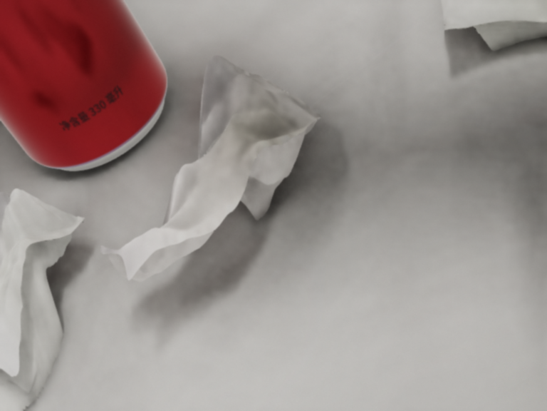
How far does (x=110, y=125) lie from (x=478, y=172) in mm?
124

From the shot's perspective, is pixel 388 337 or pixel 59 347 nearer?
pixel 388 337

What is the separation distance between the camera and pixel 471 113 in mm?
288

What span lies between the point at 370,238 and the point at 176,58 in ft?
0.435

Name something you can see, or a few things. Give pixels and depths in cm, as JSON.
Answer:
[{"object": "crumpled white tissue", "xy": [262, 149], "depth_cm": 27.4}]

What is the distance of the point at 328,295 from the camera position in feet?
0.862

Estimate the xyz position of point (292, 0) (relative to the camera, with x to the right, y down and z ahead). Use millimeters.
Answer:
(7, -74, 366)

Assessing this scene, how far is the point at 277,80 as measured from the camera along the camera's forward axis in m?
0.336

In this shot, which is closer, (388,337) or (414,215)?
(388,337)

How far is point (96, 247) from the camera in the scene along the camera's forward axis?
31.5 centimetres

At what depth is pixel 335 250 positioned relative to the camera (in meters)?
0.273

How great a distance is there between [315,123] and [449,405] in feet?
0.343

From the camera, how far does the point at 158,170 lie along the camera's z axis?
1.078ft

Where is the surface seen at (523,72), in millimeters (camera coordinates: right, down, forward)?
(72, -38, 291)

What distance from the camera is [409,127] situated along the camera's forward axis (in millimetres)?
294

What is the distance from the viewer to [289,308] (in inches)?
10.43

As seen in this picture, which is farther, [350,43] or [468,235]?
[350,43]

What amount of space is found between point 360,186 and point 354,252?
24mm
